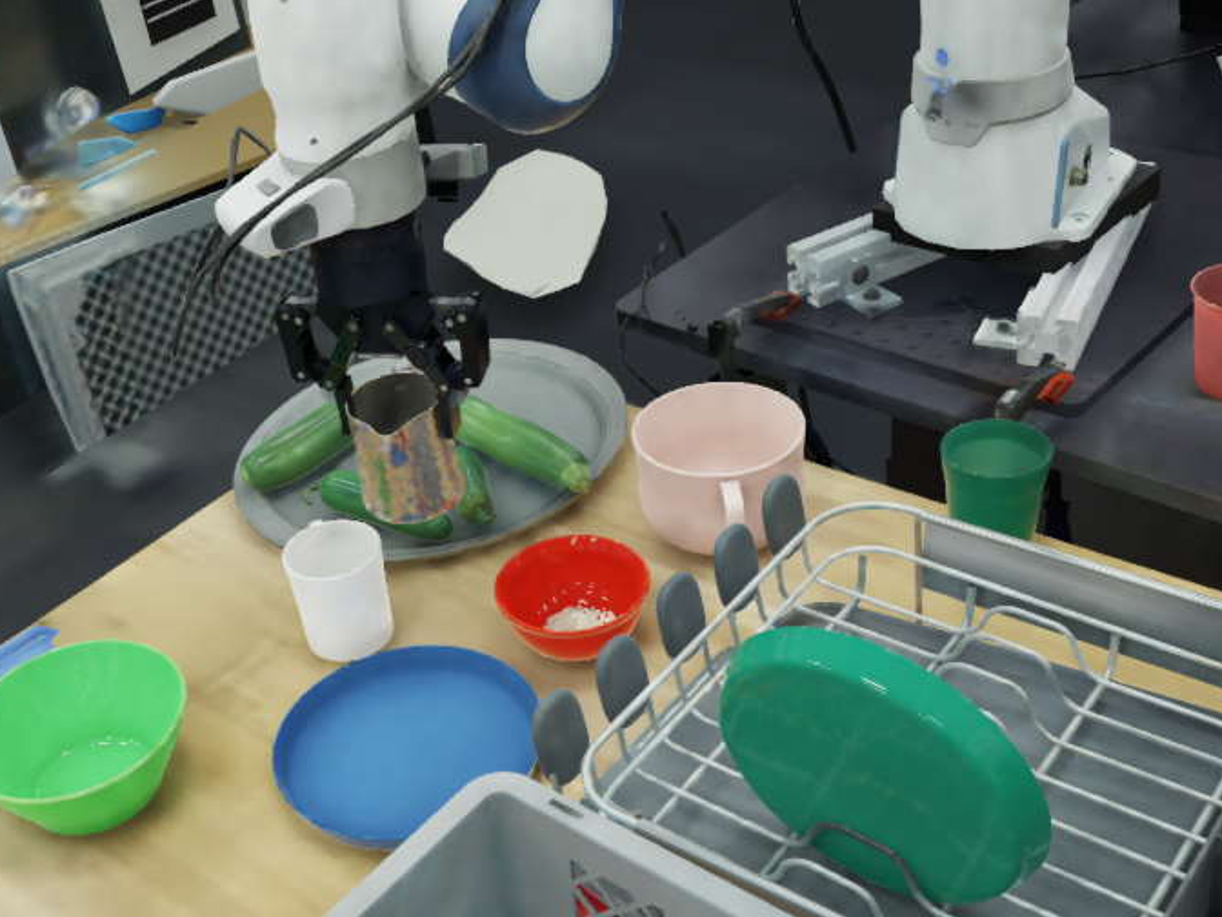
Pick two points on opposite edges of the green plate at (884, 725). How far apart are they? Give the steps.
Real size ≈ 17.6 cm
Edge pixels: (722, 683), (1050, 845)
Apparent size = √((1050 - 722)² + (845 - 683)²) = 366 px
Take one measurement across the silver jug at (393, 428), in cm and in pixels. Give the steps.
Real size ≈ 10.9 cm
Edge pixels: (377, 377), (424, 520)
Apparent size = √((424 - 377)² + (520 - 377)²) = 151 px
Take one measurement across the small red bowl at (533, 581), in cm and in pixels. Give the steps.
Real size ≈ 10.9 cm
Edge pixels: (514, 632), (636, 551)
Apparent size = √((636 - 514)² + (632 - 551)²) = 146 px
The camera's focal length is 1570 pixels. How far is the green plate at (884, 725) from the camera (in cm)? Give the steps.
Distance = focal length · real size / apparent size = 1570 · 17.6 / 366 = 75.5 cm
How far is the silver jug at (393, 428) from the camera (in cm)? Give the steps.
Distance = focal length · real size / apparent size = 1570 · 10.9 / 151 = 113.3 cm
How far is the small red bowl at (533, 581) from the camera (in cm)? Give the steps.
Distance = focal length · real size / apparent size = 1570 · 10.9 / 146 = 117.2 cm
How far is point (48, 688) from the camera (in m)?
1.11
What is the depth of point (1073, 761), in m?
0.92
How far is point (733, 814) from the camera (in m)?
0.91
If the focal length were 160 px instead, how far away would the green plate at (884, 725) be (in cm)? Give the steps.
Distance = focal length · real size / apparent size = 160 · 17.6 / 366 = 7.7 cm
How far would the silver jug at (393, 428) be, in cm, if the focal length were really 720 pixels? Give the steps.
Distance = focal length · real size / apparent size = 720 · 10.9 / 151 = 52.0 cm
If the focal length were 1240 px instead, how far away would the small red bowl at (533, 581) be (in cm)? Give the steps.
Distance = focal length · real size / apparent size = 1240 · 10.9 / 146 = 92.6 cm
